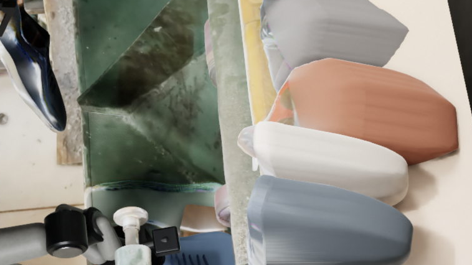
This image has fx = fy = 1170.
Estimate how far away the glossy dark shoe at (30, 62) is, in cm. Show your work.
Real size ≈ 8.1 cm
Edges: (9, 76), (49, 51)
Size in pixels = √((49 − 9)² + (76 − 51)²) = 47 px
Distance from the camera = focal length × real size ÷ size in pixels = 1170 × 8.1 ÷ 47 = 201.6 cm
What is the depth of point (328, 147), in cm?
145.4
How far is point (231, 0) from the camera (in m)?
1.742
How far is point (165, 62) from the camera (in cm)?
211.0
